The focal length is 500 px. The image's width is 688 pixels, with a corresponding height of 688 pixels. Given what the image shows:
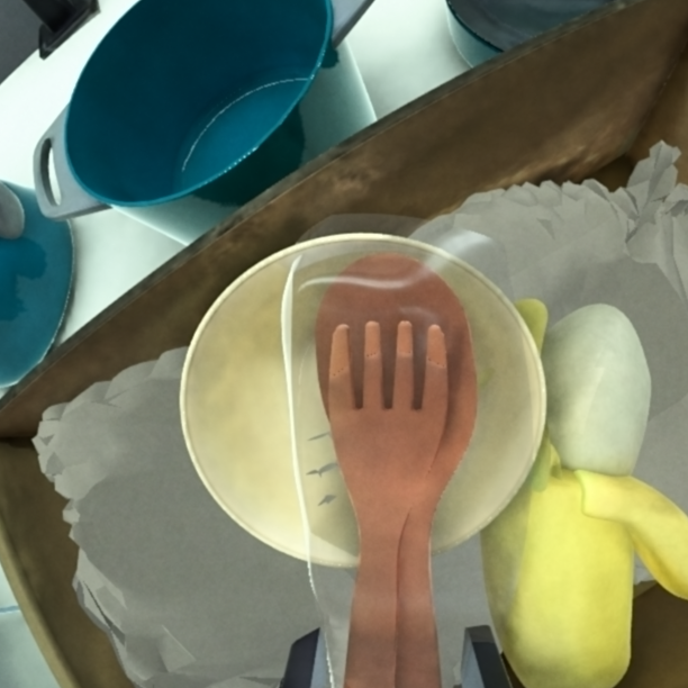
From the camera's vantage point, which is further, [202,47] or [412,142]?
[202,47]

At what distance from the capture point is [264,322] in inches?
4.91

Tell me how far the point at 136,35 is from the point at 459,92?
0.168m

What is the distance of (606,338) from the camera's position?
118mm

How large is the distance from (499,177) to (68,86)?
0.320 m

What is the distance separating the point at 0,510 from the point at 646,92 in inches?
8.68

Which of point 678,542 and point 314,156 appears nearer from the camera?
point 678,542

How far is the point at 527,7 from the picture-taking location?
0.170 metres

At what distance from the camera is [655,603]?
5.43 inches

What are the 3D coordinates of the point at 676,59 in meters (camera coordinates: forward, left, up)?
(0.107, -0.099, 0.084)

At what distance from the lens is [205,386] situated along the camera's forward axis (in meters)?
0.113

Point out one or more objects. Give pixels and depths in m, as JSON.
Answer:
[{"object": "teal pot", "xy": [207, 84], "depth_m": 0.220}]

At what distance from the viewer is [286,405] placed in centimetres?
13.9

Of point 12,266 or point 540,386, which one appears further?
point 12,266

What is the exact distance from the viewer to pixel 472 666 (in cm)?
9.9

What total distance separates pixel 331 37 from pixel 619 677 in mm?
207

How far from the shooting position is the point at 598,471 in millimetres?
108

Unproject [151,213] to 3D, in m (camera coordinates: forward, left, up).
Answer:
(0.145, 0.061, 0.040)
